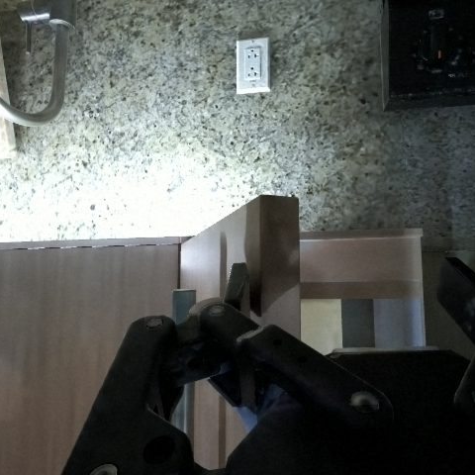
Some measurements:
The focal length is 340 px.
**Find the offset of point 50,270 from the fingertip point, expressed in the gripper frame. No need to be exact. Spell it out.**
Left: twenty-nine centimetres; down: eleven centimetres; forward: twenty-one centimetres

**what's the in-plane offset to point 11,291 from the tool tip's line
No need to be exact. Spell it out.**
Left: thirty-four centimetres; down: thirteen centimetres

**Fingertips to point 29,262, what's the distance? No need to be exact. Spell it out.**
Forty centimetres

